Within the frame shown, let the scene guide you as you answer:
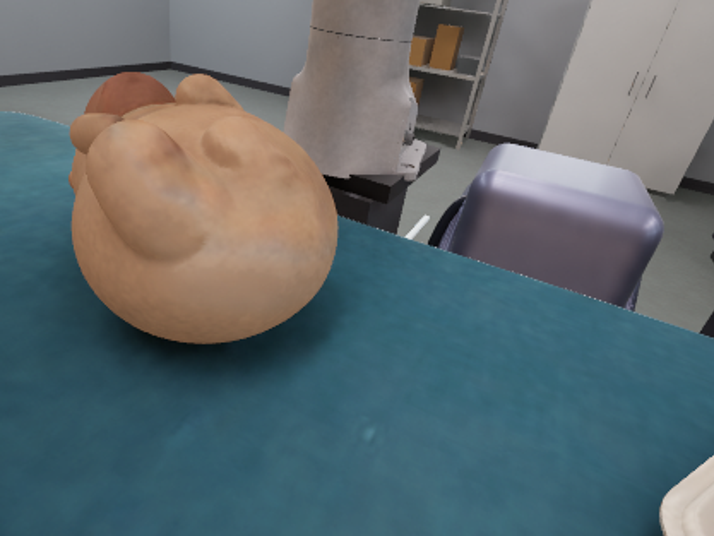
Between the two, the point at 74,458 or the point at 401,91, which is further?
the point at 401,91

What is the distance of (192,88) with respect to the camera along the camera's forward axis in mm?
251

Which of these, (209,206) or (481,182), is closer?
(209,206)

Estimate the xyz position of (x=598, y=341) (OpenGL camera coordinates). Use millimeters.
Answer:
(165, -50, -340)

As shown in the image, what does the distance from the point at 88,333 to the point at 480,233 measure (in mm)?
449

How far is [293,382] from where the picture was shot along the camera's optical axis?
0.828ft

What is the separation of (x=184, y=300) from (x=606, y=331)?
29.8 cm

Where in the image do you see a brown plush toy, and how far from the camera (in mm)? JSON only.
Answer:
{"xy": [163, 185], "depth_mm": 180}

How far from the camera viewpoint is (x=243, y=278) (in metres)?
0.21

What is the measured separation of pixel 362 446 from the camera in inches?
8.91

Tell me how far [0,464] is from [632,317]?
406mm

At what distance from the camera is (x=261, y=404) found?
0.23 m

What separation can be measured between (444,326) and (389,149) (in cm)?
25.2

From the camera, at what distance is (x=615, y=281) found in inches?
21.59

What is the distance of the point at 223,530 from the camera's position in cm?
18.0

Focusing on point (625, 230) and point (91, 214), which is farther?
point (625, 230)

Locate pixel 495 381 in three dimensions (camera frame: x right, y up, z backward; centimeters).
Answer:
(8.0, -6.6, -28.5)

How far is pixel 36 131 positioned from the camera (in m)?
0.51
